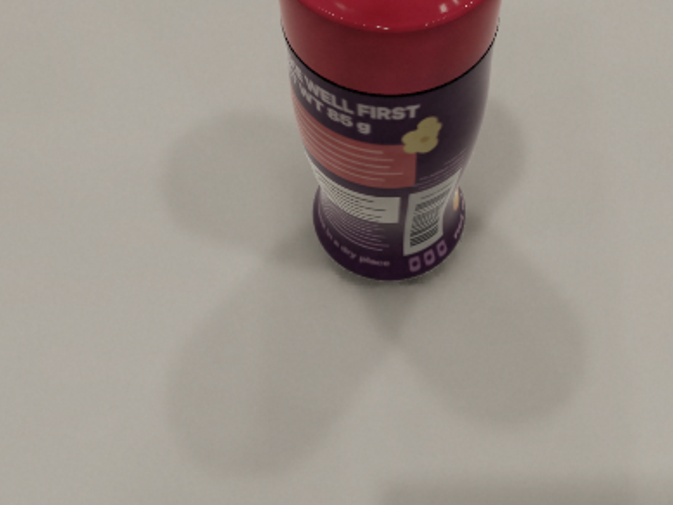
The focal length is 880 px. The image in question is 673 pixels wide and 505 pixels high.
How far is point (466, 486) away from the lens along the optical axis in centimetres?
24.5

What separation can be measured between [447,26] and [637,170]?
145 mm

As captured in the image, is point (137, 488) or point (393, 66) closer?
point (393, 66)

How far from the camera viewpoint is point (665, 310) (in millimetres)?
265

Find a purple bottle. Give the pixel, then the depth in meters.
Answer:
[369, 227], 0.246 meters

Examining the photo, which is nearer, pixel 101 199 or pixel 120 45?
pixel 101 199

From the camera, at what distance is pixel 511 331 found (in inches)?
10.42

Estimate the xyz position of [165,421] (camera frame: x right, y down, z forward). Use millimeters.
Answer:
(-49, 48, 258)

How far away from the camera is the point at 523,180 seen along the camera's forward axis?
11.35 inches

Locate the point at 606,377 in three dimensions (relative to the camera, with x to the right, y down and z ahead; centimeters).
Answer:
(8.0, 3.7, 25.7)

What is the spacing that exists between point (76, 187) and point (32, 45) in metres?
0.065

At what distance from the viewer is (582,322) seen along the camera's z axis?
265 mm

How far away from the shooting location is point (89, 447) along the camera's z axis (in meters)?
0.256

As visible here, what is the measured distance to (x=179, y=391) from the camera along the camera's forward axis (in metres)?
0.262

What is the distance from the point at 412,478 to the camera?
0.247 meters

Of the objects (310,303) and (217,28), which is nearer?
(310,303)

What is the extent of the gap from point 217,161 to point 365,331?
0.079 m

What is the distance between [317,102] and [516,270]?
10.5 cm
